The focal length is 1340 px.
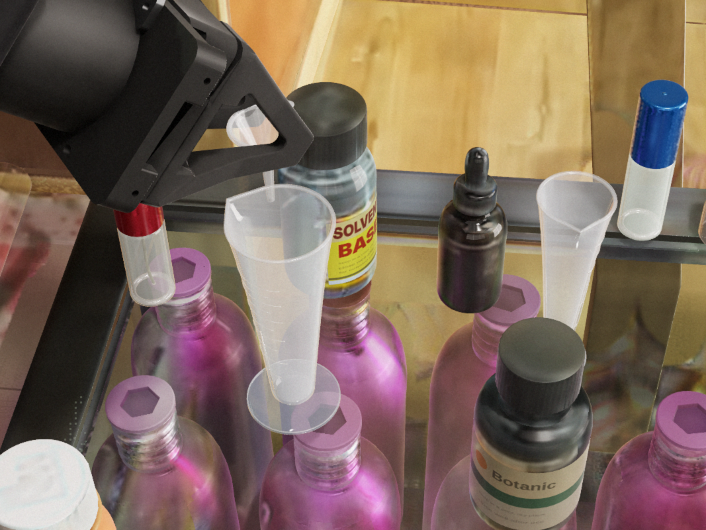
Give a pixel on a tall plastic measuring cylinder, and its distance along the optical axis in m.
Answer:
[564, 246], 0.616 m

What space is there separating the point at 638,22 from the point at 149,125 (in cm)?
42.8

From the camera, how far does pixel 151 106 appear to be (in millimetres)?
431

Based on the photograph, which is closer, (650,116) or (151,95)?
(151,95)

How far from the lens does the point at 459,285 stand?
70.1cm

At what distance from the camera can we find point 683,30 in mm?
779

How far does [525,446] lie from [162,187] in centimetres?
20.3

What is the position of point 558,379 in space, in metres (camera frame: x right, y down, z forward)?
(0.084, 0.047, 0.549)

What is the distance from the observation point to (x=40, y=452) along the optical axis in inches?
20.17

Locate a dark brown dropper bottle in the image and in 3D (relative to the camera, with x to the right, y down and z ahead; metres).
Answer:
(466, 279), at (0.059, 0.008, 0.696)

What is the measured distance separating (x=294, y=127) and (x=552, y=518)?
8.80 inches

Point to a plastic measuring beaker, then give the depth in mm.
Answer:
(290, 273), 581 mm

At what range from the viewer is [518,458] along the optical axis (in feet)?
1.886

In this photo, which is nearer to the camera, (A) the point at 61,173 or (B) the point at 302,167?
(B) the point at 302,167

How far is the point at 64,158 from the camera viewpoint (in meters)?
0.456

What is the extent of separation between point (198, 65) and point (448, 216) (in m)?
0.279

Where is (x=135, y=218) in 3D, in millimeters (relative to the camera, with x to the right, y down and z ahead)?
(-109, -23, 675)

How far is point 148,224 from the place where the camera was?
0.680 metres

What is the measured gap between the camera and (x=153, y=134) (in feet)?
1.414

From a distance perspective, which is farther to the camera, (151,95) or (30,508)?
(30,508)
